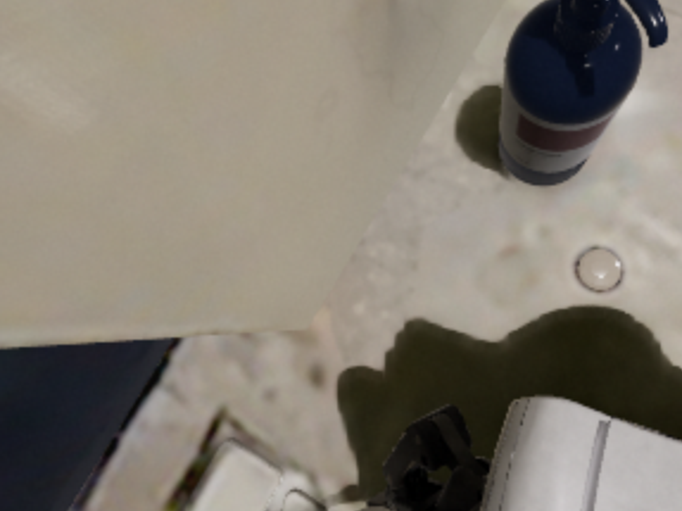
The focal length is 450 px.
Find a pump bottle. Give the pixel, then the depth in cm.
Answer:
[557,89], 20.9 cm

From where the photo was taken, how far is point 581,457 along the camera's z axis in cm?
9.8

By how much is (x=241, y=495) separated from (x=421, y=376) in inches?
6.65

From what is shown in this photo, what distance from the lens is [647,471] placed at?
0.098 m

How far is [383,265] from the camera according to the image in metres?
0.369

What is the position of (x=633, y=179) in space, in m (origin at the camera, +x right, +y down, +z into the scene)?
(0.234, -0.060, 0.311)

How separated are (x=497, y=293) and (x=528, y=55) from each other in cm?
18.1

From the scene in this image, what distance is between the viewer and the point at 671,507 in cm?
9.4

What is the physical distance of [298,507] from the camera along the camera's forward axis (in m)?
0.353

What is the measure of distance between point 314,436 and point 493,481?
0.282 meters

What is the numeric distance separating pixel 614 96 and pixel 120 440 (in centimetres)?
45.7

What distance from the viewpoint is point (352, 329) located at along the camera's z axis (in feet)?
1.215

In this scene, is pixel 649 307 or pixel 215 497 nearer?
pixel 649 307

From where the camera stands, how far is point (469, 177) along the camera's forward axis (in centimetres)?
35.5

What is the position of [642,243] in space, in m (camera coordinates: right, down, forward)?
(0.236, -0.009, 0.303)

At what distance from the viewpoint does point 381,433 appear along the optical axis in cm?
35.1
